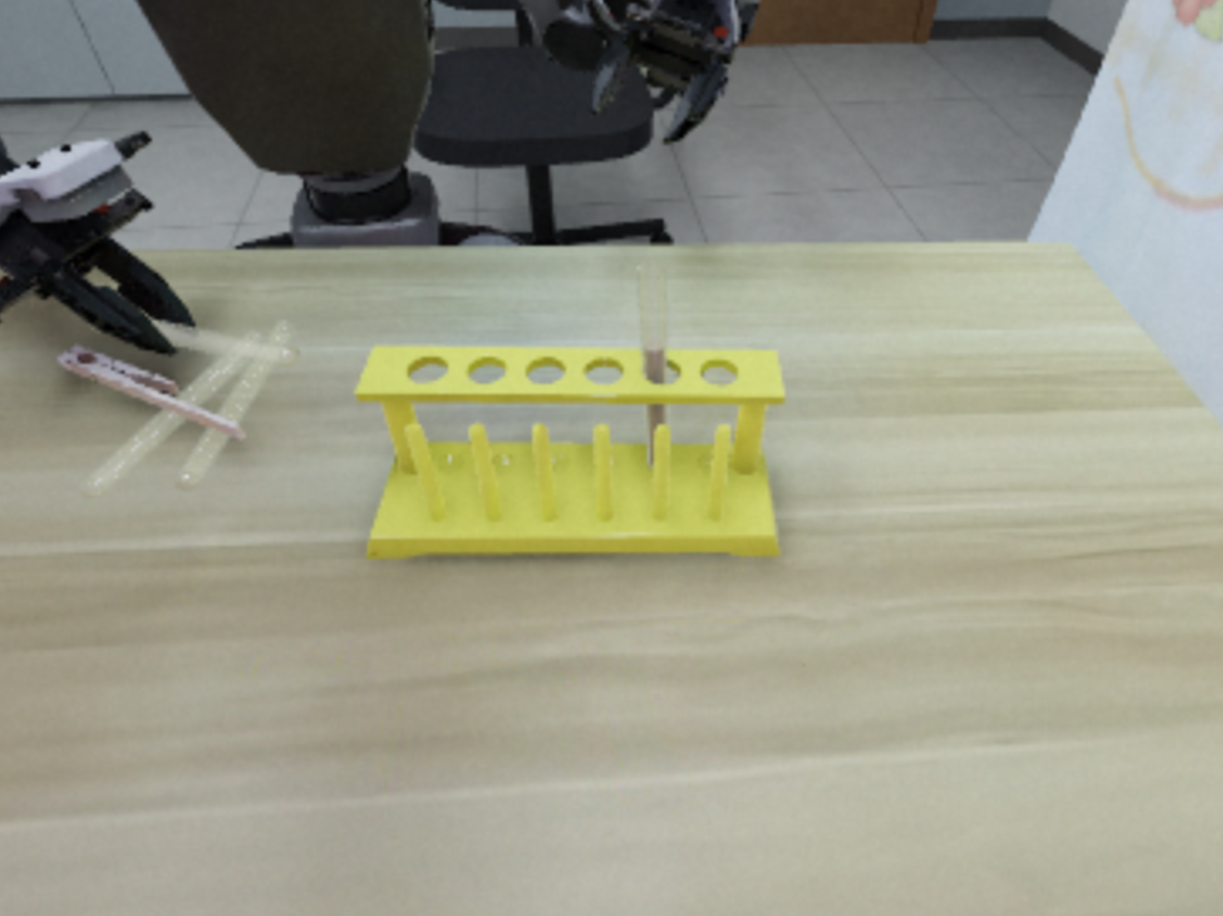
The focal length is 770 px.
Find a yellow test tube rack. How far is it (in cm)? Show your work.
Pixel: (618, 506)
Edge pixels: (395, 452), (764, 452)
Span in pixels = 764 − 395 = 369 px
Physical span ≈ 21.7 cm
Depth = focal length × physical span / span in pixels = 770 × 21.7 / 369 = 45.3 cm
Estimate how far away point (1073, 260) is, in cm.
69.5
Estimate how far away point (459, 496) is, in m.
0.450
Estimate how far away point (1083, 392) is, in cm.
56.5
